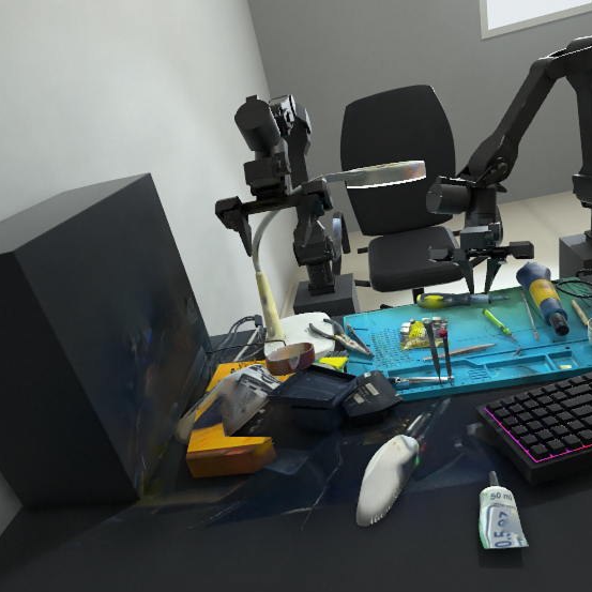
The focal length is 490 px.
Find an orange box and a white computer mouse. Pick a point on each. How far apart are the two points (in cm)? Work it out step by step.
Orange box: at (231, 454), depth ≈ 66.9 cm
White computer mouse: at (378, 483), depth ≈ 58.2 cm
Difference in the image plane ≈ 18.6 cm
Depth difference = 66.9 − 58.2 = 8.7 cm
Total distance = √(difference in the image plane² + depth difference²) = √(18.6² + 8.7²) = 20.5 cm
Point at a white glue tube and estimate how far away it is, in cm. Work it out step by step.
Position in the image: (495, 520)
Edge pixels: (487, 488), (506, 547)
Apparent span = √((506 − 487)² + (547 − 488)²) = 62 px
Real span ≈ 6.7 cm
Depth = focal length × real span / apparent span = 490 × 6.7 / 62 = 53.0 cm
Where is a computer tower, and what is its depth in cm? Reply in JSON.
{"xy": [31, 327], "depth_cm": 56.7}
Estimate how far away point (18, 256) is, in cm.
53.2
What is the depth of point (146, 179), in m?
0.85
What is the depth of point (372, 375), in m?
0.77
